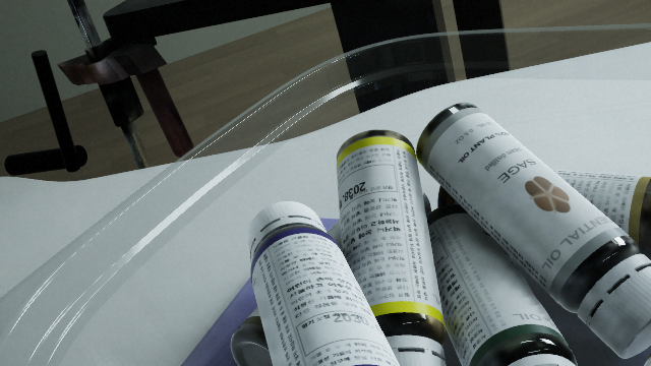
Input: In this photo, does the white bottle at 327,326 lie less than 10in from the point the shot was taken from?
Output: yes
Input: What's the camera's distance to pixel 296,286? Tell me briefly.
Output: Estimated at 5.8in.
Input: Which one is farther, camera-wise: pixel 32,250 or pixel 453,186? Answer in a sentence.
Output: My answer is pixel 32,250.
Input: Need depth of pixel 389,303 from the camera. Tell me briefly.
Output: 6.4in from the camera.
Input: Which is nearer to the camera, would you say: pixel 577,236 or pixel 283,338? Tell me briefly.
Output: Looks like pixel 283,338.
Input: How far is the white bottle at 327,326 to pixel 453,186? Tell me briefly.
Output: Straight line: 2.8in.
